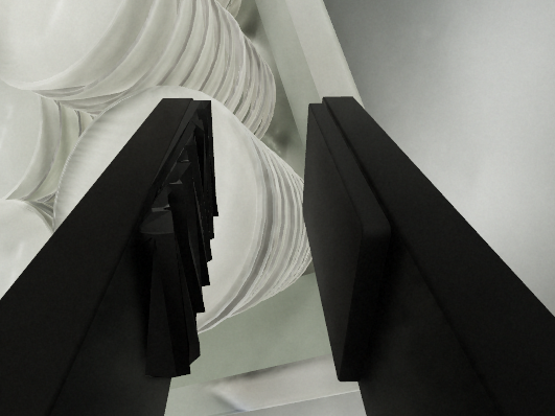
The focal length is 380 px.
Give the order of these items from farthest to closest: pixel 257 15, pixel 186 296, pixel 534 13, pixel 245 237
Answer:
pixel 257 15
pixel 534 13
pixel 245 237
pixel 186 296

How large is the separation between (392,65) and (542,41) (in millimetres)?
79

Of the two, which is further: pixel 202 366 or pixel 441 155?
pixel 441 155

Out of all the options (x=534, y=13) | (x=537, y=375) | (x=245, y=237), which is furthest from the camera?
(x=534, y=13)

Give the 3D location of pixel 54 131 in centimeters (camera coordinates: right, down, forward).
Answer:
(-10.7, -3.7, 17.8)

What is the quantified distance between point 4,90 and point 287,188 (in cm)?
17.3

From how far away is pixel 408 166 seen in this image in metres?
0.05

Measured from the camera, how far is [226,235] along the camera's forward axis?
123 mm

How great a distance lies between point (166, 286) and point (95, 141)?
0.10 metres

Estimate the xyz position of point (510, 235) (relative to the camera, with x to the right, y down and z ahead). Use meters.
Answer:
(0.125, 0.015, 0.211)

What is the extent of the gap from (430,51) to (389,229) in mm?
232

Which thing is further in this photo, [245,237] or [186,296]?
[245,237]

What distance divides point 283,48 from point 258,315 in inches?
5.68

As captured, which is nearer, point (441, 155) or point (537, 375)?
point (537, 375)

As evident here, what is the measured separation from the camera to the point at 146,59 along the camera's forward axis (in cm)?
12.7

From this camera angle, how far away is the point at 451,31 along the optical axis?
0.23 meters

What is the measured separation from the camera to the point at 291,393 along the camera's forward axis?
5.54 inches

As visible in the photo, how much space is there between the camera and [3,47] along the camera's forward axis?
0.13m

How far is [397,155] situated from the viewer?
0.06 m

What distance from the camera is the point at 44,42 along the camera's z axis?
0.14 m

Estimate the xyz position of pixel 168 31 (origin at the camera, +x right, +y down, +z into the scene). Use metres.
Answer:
(-0.039, -0.062, 0.132)

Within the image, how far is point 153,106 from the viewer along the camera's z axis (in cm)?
11.8
